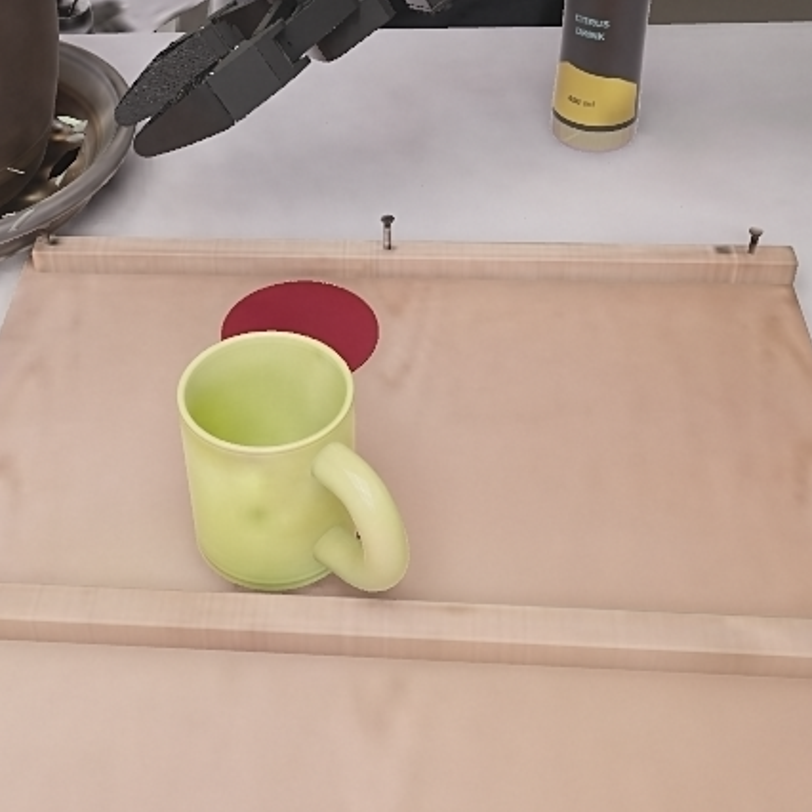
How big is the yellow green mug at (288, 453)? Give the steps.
Real span ≈ 11.8 cm
Edge pixels: (271, 331), (308, 584)
Span in pixels = √((308 - 271)² + (584 - 331)²) = 256 px
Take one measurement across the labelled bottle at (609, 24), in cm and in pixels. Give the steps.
Real span ≈ 5.3 cm
Edge pixels: (562, 19), (646, 28)
Span in pixels = √((646 - 562)² + (28 - 19)²) = 84 px
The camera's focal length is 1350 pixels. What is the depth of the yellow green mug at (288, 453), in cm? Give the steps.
Depth = focal length × real span / span in pixels = 1350 × 11.8 / 256 = 62.2 cm
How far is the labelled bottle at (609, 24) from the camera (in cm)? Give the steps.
Depth = focal length × real span / span in pixels = 1350 × 5.3 / 84 = 85.2 cm
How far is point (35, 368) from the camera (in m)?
0.760
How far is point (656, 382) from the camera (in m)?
0.731
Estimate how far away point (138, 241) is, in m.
0.824
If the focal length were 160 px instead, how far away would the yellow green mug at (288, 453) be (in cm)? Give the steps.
Depth = focal length × real span / span in pixels = 160 × 11.8 / 256 = 7.4 cm
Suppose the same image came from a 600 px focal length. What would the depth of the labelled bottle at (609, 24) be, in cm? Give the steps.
Depth = focal length × real span / span in pixels = 600 × 5.3 / 84 = 37.9 cm
